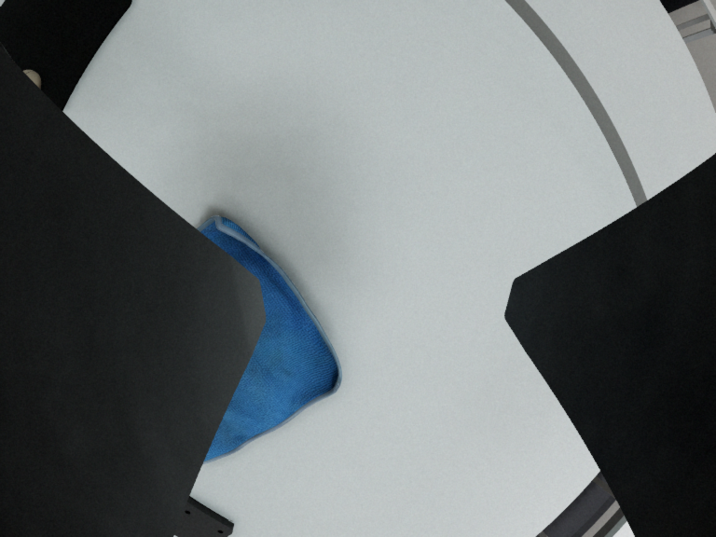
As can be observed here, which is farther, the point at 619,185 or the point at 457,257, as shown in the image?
the point at 619,185

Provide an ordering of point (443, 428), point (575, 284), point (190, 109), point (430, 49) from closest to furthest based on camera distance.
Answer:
point (575, 284), point (190, 109), point (430, 49), point (443, 428)

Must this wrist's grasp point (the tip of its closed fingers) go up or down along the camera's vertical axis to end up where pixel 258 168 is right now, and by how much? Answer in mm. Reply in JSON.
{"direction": "up", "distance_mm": 78}

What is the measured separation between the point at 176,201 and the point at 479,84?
0.266 m

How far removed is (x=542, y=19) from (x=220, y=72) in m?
0.352

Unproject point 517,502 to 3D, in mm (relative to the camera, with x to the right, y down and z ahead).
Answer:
(217, 318, 300)

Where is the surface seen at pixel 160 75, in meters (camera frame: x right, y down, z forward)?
(-0.156, -0.153, 0.179)

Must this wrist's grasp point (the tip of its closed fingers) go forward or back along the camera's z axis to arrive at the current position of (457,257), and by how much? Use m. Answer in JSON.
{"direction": "forward", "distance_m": 0.167}

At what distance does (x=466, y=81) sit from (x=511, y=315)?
24.0cm

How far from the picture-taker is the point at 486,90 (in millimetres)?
231

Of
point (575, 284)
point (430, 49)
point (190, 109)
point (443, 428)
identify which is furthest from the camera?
point (443, 428)

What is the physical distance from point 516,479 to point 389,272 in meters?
0.316

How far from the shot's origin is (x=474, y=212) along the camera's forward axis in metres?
0.239

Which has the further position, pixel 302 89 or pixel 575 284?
pixel 302 89

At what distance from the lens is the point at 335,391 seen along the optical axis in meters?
0.207

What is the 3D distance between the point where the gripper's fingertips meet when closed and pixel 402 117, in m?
0.193

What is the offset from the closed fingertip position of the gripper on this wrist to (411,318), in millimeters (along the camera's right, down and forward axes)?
(34, 31, 165)

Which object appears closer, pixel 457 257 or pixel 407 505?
pixel 457 257

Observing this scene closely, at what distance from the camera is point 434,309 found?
0.241 m

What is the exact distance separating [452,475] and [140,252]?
1.137 feet

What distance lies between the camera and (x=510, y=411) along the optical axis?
0.271m

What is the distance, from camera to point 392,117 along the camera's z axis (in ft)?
0.717

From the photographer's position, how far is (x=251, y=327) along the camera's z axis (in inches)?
2.51

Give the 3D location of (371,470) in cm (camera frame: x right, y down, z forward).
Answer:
(1.2, 18.7, 24.7)

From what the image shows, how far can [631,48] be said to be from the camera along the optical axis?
0.896ft

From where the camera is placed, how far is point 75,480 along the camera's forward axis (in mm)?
15

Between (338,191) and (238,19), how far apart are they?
0.175m
